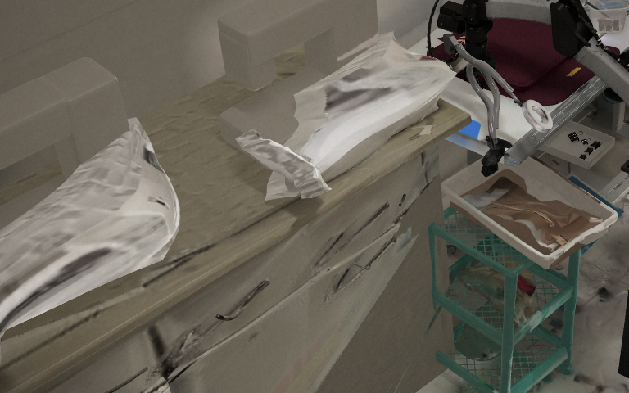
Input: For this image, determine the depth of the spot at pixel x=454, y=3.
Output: The camera sees the spot at pixel x=454, y=3 at a depth of 2.67 metres.
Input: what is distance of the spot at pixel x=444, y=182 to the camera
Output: The estimated depth of the spot at pixel x=444, y=182 from the camera is 2.75 metres.
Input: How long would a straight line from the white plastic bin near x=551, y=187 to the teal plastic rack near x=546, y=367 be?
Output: The straight-line distance between the white plastic bin near x=551, y=187 and the teal plastic rack near x=546, y=367 is 0.54 metres.
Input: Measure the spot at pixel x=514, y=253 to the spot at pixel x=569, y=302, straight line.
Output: The straight-line distance between the spot at pixel x=514, y=253 and the spot at pixel x=569, y=302 is 0.21 metres.
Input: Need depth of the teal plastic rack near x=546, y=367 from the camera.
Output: Relative to the camera, the teal plastic rack near x=546, y=367 sits at a depth of 2.96 metres.
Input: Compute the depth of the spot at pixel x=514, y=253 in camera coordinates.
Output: The depth at the spot at pixel x=514, y=253 is 2.97 metres.
